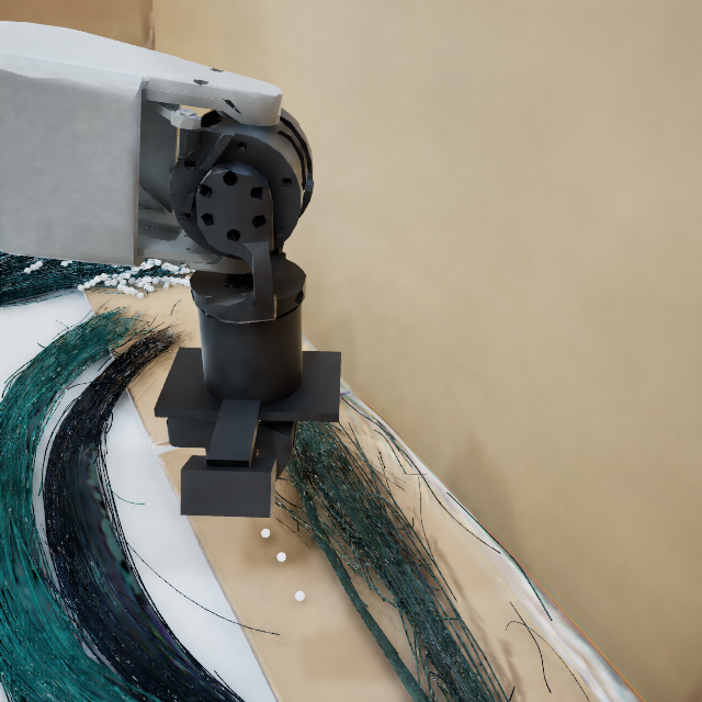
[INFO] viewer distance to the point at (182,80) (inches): 12.1
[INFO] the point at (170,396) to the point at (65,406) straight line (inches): 8.9
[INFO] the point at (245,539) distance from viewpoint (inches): 18.1
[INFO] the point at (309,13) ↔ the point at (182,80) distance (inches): 11.9
